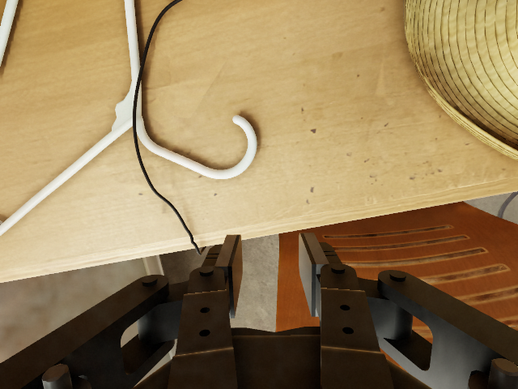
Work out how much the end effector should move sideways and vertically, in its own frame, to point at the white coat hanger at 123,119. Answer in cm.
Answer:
Left: 12.2 cm and up: 6.4 cm
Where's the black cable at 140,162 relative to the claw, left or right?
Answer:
Left
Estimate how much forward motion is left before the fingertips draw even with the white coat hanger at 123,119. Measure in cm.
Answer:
About 13.2 cm
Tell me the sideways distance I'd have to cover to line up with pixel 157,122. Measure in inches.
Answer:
Left: 3.8 in
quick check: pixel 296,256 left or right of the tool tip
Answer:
Right
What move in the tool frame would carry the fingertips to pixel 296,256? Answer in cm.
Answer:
Right: 4.4 cm, down: 12.5 cm and forward: 27.6 cm
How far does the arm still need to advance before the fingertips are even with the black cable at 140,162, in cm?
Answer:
About 12.1 cm
